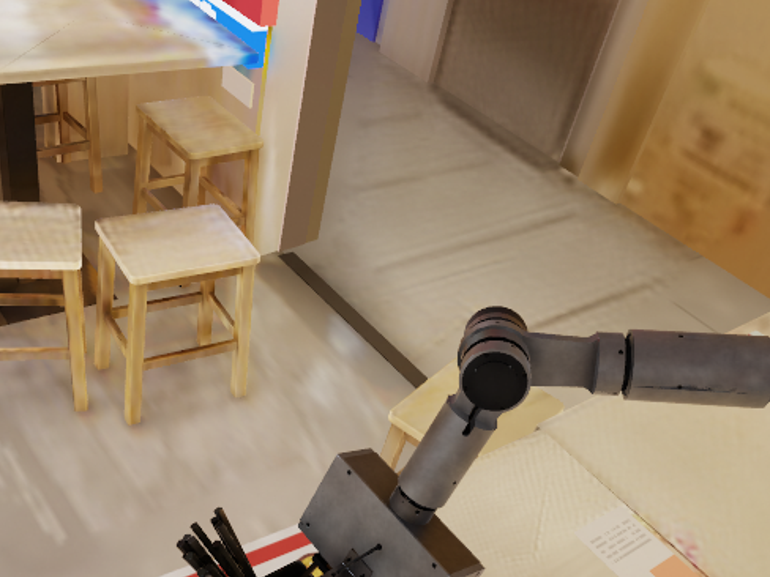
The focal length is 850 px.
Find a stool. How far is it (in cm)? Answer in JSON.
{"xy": [223, 139], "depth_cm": 237.4}
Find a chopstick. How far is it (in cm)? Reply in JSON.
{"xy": [250, 573], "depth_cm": 75.2}
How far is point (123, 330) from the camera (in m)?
2.368
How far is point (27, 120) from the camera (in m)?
2.140
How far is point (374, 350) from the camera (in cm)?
250.6
